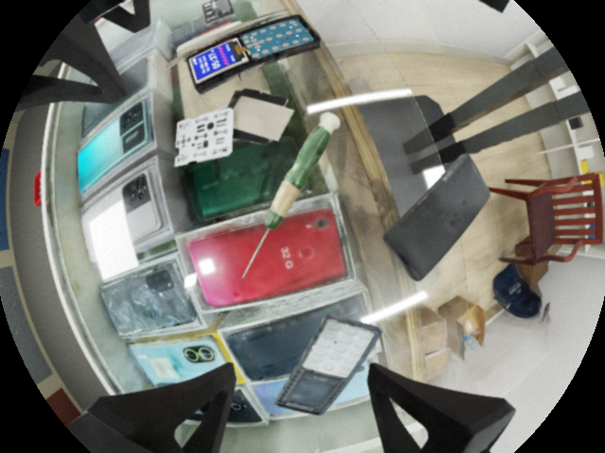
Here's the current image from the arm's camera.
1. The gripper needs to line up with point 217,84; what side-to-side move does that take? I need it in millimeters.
left by 69 millimeters
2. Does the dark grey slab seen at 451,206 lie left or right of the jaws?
right
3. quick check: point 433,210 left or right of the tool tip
right
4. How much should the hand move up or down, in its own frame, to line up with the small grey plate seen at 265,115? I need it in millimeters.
up by 158 millimeters
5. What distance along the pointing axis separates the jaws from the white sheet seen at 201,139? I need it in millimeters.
52 millimeters
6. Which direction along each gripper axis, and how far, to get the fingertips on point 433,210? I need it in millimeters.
right by 98 millimeters; up by 88 millimeters; forward by 48 millimeters
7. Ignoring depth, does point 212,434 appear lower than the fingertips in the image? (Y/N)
Y
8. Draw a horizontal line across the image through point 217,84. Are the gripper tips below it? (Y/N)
Y
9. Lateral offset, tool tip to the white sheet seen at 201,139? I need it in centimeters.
left by 7.6 centimeters
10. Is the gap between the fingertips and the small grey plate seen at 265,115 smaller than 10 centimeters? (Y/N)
N
